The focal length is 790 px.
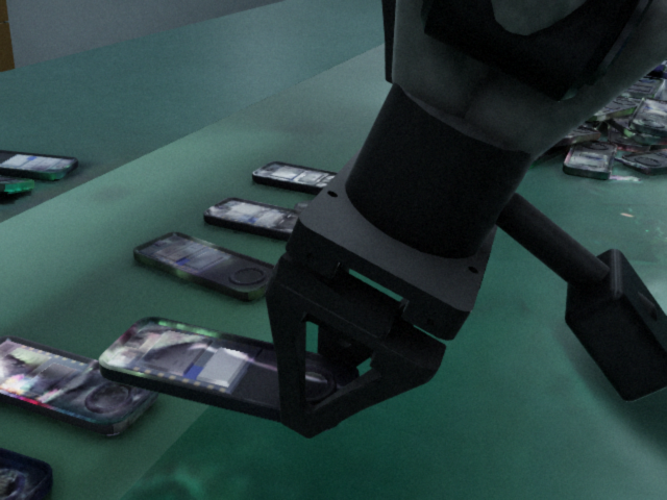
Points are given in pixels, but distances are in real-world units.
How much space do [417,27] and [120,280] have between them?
0.367m

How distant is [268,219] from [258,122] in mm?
312

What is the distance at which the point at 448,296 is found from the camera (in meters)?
0.257

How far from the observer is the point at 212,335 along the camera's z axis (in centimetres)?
37.6

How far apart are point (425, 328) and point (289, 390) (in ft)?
0.255

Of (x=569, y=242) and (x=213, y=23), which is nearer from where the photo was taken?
(x=569, y=242)

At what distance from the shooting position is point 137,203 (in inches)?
26.83

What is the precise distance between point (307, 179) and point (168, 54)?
620mm

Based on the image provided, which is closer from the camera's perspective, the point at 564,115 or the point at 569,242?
the point at 564,115

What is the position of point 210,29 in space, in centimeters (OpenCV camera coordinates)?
(-22.9, -40.9, 145.9)

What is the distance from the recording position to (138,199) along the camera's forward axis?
690 mm

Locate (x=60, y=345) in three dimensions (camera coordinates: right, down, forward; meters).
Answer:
(-0.164, 0.058, 0.474)

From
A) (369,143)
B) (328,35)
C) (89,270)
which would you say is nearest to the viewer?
(369,143)

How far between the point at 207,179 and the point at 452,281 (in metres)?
0.508

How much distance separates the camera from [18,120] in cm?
89.0

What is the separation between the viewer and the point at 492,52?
220 mm

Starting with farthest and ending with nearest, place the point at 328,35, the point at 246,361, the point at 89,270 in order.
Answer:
1. the point at 328,35
2. the point at 89,270
3. the point at 246,361

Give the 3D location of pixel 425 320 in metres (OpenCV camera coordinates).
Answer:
(0.030, 0.023, 0.257)

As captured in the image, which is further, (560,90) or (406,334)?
(406,334)

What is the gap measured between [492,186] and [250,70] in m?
0.952

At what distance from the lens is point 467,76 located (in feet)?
0.827

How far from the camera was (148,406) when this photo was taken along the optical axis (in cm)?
41.8

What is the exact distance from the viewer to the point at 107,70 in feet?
3.707
